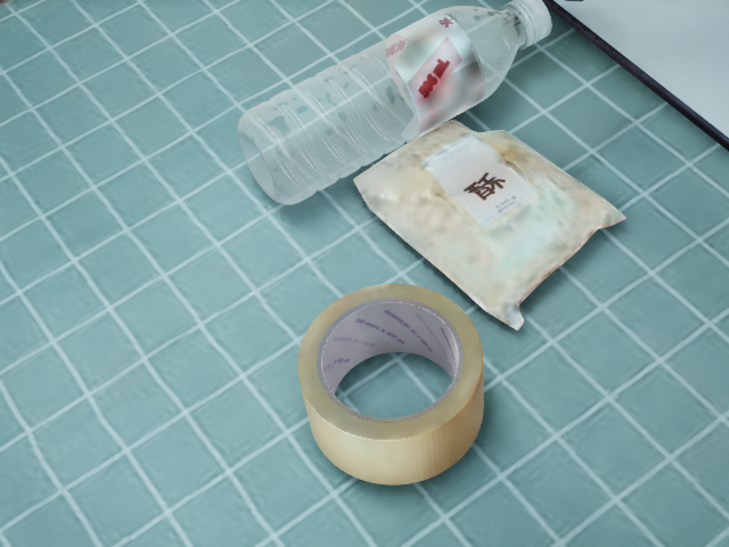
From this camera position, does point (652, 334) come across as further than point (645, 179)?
No

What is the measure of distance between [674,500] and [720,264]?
0.16m

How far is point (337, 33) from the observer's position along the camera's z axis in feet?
2.80

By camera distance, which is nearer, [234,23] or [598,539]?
[598,539]

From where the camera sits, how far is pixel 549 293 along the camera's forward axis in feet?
2.31

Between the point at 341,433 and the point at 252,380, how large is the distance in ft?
0.32

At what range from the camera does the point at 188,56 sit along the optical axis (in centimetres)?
85.3

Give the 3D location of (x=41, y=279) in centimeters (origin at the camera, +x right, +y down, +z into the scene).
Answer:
(-20.1, 0.4, 74.2)

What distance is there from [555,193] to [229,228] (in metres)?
0.20

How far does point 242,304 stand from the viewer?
718mm

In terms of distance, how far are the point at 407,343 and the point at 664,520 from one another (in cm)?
16.9

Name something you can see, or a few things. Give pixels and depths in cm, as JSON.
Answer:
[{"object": "clear plastic bottle", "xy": [350, 95], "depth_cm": 72.6}, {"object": "yellowish tape roll", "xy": [398, 445], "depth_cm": 60.1}, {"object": "beige food bag", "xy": [505, 215], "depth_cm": 70.5}]

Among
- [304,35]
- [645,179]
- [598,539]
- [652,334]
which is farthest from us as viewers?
[304,35]

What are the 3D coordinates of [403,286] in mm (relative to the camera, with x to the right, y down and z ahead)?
(22, 7, 653)

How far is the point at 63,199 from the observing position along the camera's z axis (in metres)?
0.78

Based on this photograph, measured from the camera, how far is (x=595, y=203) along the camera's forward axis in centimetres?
71.9

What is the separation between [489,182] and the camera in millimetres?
724

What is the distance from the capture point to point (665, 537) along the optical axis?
608 mm
